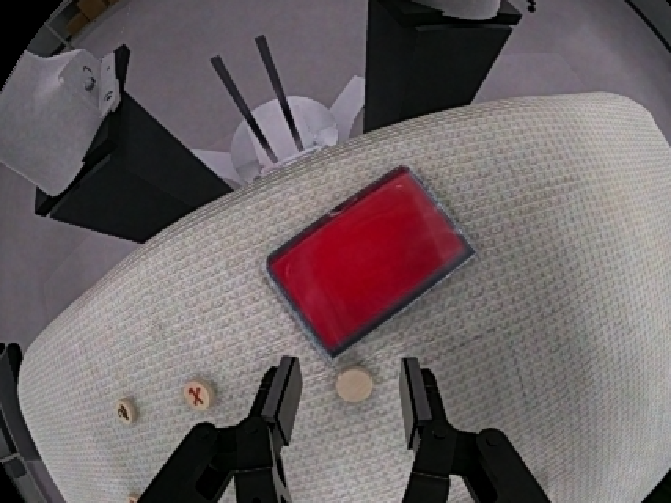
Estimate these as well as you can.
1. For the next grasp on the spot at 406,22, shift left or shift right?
right
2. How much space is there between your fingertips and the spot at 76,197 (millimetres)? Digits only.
381
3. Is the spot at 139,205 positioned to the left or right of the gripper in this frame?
left
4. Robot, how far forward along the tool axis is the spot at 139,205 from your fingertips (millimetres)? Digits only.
225
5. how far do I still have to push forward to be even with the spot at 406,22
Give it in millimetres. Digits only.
210
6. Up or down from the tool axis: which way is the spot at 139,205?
up
